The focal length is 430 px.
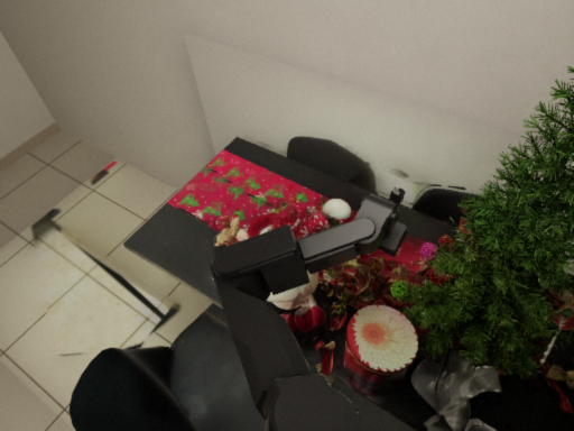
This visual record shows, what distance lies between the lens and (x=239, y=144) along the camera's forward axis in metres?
1.690

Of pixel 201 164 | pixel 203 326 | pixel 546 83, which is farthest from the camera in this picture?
pixel 201 164

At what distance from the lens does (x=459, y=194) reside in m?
1.311

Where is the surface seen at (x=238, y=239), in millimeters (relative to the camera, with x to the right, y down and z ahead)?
(-145, 72, 1268)

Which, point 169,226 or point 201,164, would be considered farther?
point 201,164

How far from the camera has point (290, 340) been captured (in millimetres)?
667

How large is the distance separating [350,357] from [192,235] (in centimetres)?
68.5

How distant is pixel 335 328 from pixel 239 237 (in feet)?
1.245

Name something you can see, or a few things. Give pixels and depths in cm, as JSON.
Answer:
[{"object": "round red tin", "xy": [373, 385], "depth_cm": 100.3}]

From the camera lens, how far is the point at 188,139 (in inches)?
83.61

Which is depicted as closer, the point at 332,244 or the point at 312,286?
the point at 332,244

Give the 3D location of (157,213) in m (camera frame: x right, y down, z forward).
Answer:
(-0.451, -0.006, 1.488)

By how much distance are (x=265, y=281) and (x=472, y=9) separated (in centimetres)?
77.2

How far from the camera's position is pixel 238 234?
4.151 feet

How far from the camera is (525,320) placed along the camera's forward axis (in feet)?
2.872

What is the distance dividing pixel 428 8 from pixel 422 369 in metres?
0.884

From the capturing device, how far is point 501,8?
94.1 cm

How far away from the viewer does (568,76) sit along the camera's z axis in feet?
3.142
